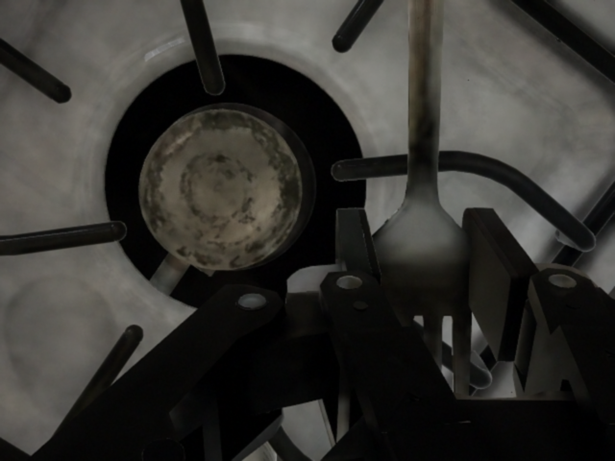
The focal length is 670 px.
1. How far apart, point to point, are the spot at pixel (297, 318) and the stove grate @ (579, 233)? (Unit: cm) No need to be exact.
12 cm.
2. How far does the stove grate @ (579, 233) lie from the point of view of this shot? (Unit: cm) No need to be exact.
21 cm.
3. When you look at this picture and think about how far things are from the camera, which would you say is nearer, the spot at pixel (585, 441) or the spot at pixel (198, 151)?
The spot at pixel (585, 441).
